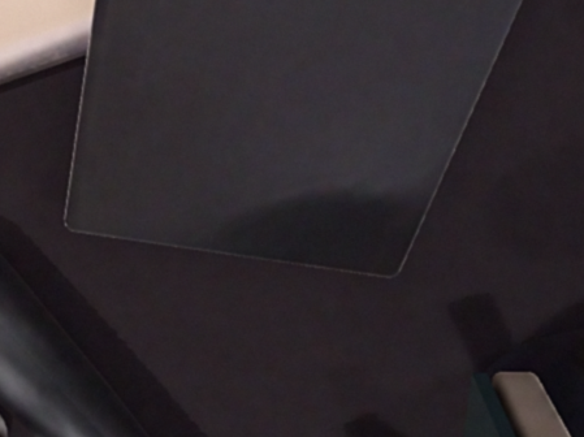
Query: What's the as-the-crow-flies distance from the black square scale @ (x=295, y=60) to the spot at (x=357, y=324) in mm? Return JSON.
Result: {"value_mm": 115}
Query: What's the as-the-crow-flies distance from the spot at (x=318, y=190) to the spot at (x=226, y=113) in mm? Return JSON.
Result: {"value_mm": 32}
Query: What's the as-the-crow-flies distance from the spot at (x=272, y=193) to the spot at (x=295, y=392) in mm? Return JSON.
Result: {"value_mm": 107}
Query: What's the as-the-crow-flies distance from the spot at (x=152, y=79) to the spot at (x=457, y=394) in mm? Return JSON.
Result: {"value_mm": 165}
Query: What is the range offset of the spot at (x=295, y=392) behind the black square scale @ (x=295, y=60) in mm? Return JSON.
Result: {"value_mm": 116}
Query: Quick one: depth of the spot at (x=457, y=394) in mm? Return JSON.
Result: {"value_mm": 358}
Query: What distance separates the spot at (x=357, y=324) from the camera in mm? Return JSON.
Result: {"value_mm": 333}
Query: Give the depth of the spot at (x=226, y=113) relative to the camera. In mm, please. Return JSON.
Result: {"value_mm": 250}
